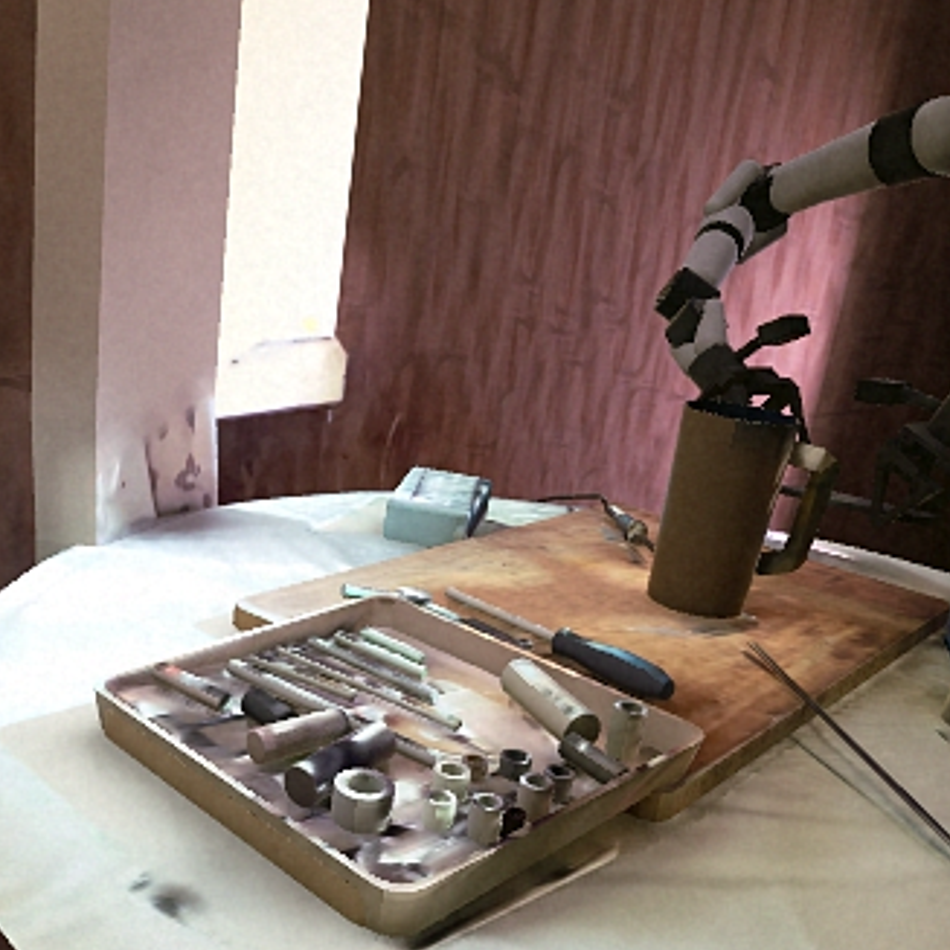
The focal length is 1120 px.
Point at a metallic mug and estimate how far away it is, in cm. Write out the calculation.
Position in the image: (733, 480)
Opposite edges: (725, 618), (767, 409)
Apparent size = sqrt((767 - 725)^2 + (618 - 409)^2) = 213 px
Physical size: about 21.7 cm
Distance from the camera = focal length * physical size / apparent size = 1120 * 21.7 / 213 = 114.1 cm
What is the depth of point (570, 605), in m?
1.11
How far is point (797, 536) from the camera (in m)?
1.12
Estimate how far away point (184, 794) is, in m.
0.74
